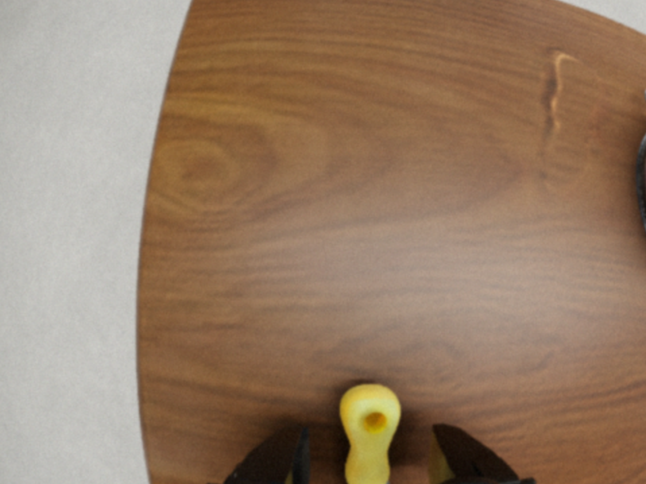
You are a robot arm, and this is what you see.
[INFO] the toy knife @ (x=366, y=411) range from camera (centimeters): 12
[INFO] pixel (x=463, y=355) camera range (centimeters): 14
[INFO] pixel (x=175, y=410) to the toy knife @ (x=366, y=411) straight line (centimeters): 9
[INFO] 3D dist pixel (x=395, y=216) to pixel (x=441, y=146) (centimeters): 4
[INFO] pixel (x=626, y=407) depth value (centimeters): 12
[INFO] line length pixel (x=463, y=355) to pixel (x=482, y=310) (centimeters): 2
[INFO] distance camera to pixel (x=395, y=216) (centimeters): 14
